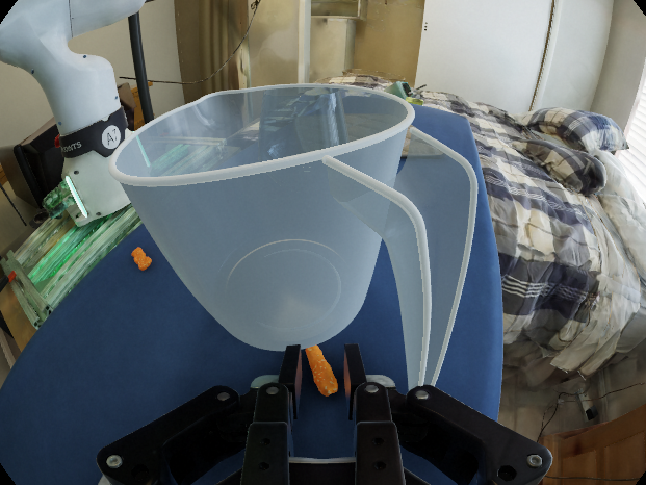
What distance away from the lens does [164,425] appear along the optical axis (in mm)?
62

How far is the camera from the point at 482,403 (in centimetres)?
11.5

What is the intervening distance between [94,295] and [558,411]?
5.270 ft

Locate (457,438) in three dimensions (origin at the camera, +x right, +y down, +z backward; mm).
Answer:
(43, 63, -63)

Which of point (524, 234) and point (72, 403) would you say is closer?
point (72, 403)

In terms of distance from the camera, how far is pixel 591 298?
0.488 metres

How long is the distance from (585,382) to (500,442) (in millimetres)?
1689

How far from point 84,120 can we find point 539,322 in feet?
3.639

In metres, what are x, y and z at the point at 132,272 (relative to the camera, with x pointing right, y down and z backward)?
(-0.161, 0.025, -0.188)

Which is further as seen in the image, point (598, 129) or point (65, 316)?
point (598, 129)

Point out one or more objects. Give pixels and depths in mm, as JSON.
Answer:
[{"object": "plaid pillow", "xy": [566, 122], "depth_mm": 950}, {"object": "white pillow", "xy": [622, 212], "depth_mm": 521}, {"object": "translucent measuring cup", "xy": [276, 275], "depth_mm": 86}]

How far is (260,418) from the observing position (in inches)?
2.86

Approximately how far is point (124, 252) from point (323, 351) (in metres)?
0.204

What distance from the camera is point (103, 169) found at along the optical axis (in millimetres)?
296

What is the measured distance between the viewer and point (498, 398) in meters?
0.119

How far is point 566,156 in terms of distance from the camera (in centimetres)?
77.2

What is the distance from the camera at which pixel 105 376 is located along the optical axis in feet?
0.392

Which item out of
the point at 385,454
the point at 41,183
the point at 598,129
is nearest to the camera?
the point at 385,454
